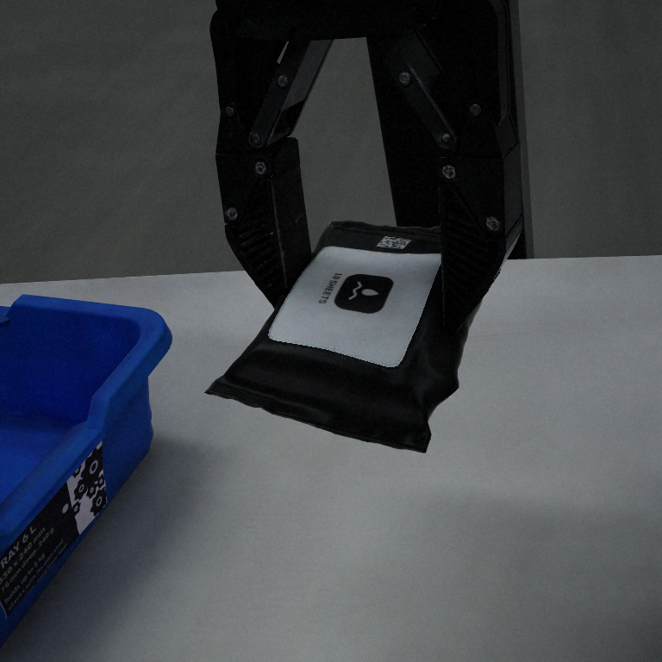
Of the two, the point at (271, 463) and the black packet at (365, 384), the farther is the point at (271, 463).
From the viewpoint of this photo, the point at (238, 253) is 15 inches away.
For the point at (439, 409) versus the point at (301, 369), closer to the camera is the point at (301, 369).
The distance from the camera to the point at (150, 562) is 18 inches.
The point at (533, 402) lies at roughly 20 inches from the camera.
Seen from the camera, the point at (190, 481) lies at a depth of 19 inches.
